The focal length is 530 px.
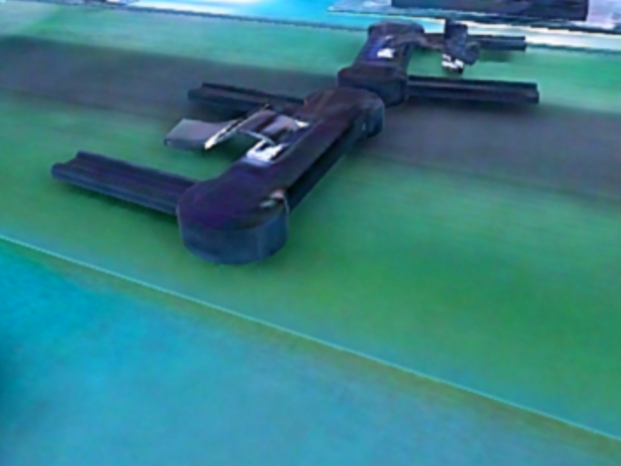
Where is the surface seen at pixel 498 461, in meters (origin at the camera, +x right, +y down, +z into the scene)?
(0.057, 0.067, 0.176)

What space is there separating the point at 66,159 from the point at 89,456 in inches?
8.34

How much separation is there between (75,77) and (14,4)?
1.192 feet

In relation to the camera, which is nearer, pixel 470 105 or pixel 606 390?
pixel 606 390

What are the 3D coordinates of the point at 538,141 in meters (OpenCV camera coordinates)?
(0.147, -0.061, 0.334)

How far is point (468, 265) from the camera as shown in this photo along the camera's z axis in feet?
0.805

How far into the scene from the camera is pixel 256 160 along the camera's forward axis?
284 millimetres

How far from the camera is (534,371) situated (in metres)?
0.200

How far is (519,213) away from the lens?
0.902 feet

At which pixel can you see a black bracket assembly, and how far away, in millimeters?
(390, 40), 440 millimeters

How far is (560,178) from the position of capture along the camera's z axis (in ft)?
0.982

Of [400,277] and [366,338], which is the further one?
[400,277]

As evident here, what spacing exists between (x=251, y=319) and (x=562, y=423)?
0.116m

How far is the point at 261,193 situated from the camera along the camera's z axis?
0.258 metres

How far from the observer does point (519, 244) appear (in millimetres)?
255

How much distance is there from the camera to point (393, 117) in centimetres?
37.1

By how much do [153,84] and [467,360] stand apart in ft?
1.139

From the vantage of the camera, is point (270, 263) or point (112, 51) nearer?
point (270, 263)
